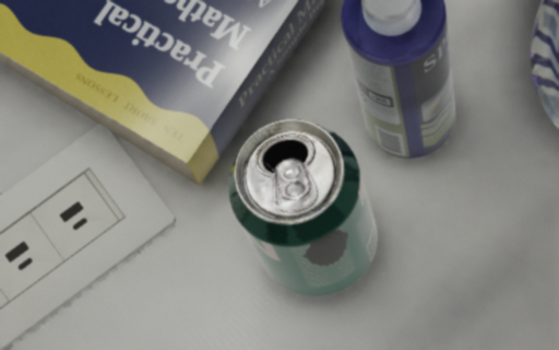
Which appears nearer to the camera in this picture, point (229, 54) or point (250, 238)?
point (250, 238)

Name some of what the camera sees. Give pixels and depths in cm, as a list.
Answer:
- spray bottle [420,77]: 77.1 cm
- green soda can [277,198]: 75.2 cm
- white power strip [74,241]: 88.5 cm

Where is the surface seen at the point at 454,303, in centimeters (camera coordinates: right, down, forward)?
(9.5, 6.9, 84.4)

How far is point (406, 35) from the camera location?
0.746 meters

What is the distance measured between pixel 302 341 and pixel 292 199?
128 millimetres

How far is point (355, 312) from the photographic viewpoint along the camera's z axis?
33.47 inches

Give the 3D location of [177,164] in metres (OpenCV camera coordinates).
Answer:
(-0.057, -0.006, 0.870)

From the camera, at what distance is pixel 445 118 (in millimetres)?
844

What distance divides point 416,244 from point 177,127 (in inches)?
5.75

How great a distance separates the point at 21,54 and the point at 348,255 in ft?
0.745

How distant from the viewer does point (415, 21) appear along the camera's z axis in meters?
0.744

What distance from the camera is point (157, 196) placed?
88.6 centimetres

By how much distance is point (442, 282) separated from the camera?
849 millimetres

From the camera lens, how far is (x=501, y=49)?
2.919 ft

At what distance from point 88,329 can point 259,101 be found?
0.162 m

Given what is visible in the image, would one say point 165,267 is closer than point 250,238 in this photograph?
No

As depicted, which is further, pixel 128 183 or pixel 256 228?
pixel 128 183

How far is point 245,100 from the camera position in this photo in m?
0.877
